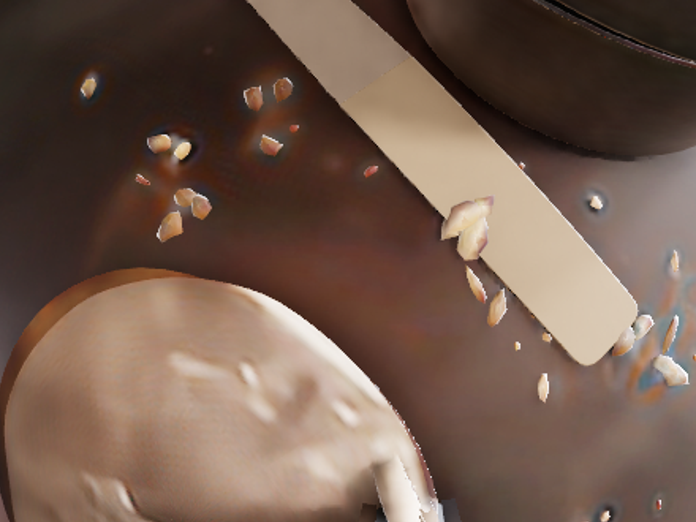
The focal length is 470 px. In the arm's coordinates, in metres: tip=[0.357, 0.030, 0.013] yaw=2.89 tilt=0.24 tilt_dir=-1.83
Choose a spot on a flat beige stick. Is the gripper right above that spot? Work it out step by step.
Flat beige stick: pixel (399, 109)
Going straight down, the gripper lands at: (409, 508)
Error right in the picture: about -0.004 m
Error up in the picture: about 0.119 m
Picture right, in the arm's axes = (cos(yaw), sin(yaw)) = (cos(2.89), sin(2.89)) = (-0.969, 0.249)
Picture up, in the arm's axes = (-sin(yaw), cos(yaw)) = (-0.249, -0.969)
Move = error right * picture right + error up * picture up = -0.004 * (-0.969, 0.249) + 0.119 * (-0.249, -0.969) = (-0.026, -0.116) m
New position = tip + move = (0.357, 0.030) + (-0.026, -0.116) = (0.331, -0.086) m
Distance to move = sqrt((-0.026)^2 + (-0.116)^2) = 0.119 m
Lined up (within 0.02 m)? 0.119 >= 0.02, so no
